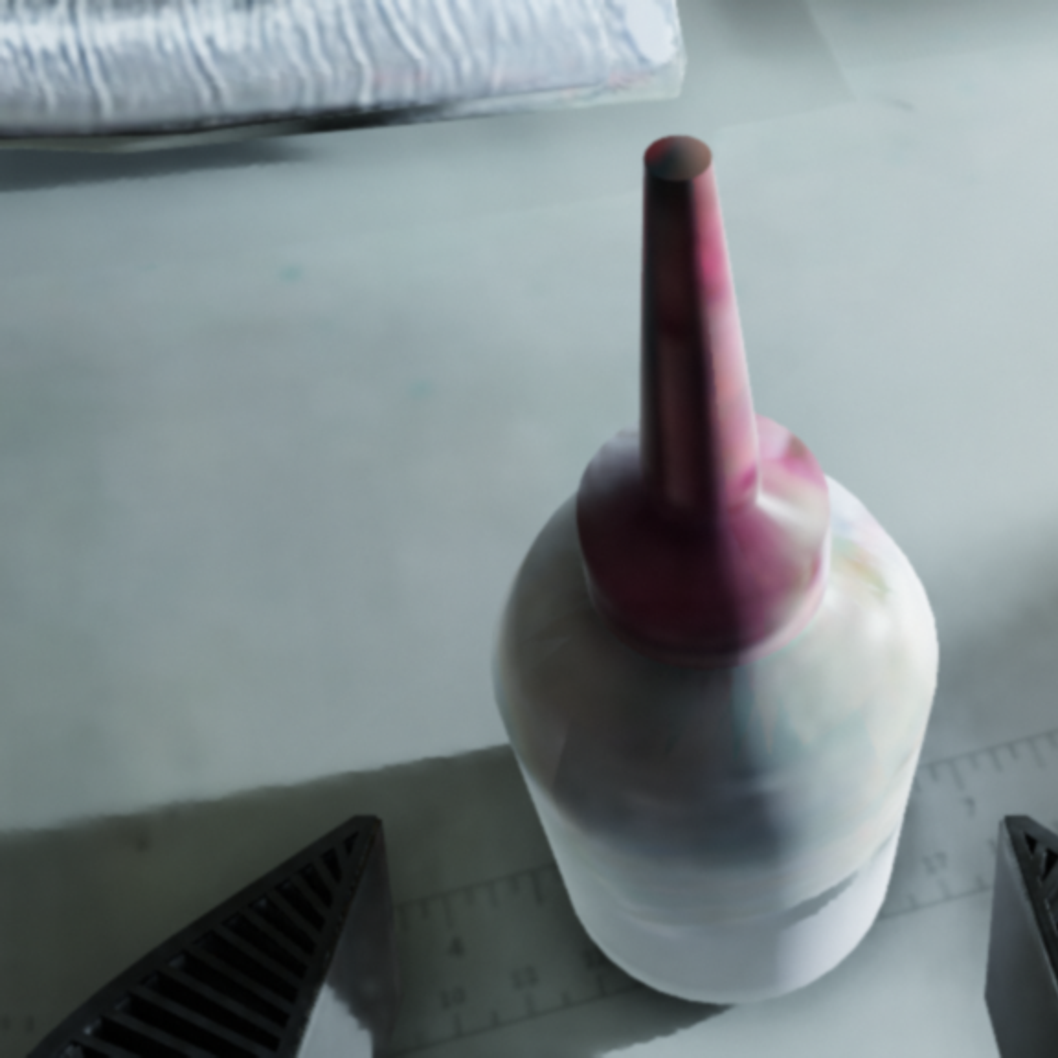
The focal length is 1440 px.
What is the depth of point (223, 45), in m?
0.253
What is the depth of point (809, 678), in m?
0.138
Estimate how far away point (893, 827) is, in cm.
16.8
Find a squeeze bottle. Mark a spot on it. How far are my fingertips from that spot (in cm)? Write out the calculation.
Where the fingertips would meet: pixel (692, 863), depth ≈ 17.9 cm
Squeeze bottle: pixel (765, 889), depth ≈ 15.5 cm
Ahead = object depth - fingertip depth = 15.5 - 17.9 = -2.4 cm
Right of the fingertips ≈ 0.8 cm
Down from the fingertips ≈ -0.3 cm
Total distance = √(ahead² + right² + down²) = √((-2.4)² + 0.8² + (-0.3)²) = 2.5 cm
